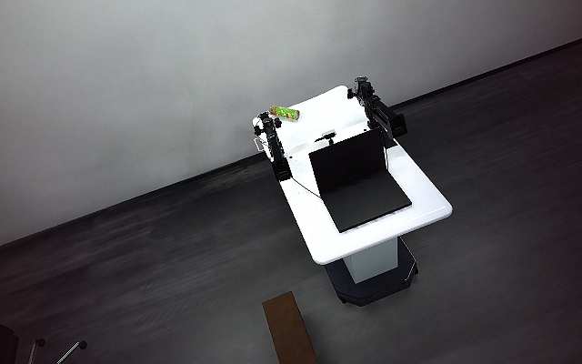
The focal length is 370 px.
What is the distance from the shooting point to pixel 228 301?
2.44 m

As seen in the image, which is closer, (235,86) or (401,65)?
(235,86)

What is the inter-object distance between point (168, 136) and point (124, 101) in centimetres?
42.1

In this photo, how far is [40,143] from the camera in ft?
8.61

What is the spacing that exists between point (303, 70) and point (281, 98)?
0.928 ft

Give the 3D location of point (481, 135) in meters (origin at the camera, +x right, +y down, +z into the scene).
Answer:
(1.541, -0.379, 2.956)

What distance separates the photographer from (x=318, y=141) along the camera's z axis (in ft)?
7.15

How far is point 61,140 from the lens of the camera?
8.710ft

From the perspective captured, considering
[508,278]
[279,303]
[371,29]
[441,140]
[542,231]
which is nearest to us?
[279,303]

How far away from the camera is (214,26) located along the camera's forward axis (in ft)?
7.91

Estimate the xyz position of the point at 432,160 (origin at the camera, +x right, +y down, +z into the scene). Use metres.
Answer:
(1.116, -0.169, 2.883)

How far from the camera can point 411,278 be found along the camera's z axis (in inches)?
86.00

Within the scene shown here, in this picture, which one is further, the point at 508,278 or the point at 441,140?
the point at 441,140

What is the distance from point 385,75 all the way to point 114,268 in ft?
8.77

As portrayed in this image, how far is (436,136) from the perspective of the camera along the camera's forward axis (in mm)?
3040

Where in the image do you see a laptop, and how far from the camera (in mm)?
[347, 183], 1898 mm

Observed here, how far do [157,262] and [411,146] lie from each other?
2211 millimetres

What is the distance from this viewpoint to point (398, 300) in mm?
2216
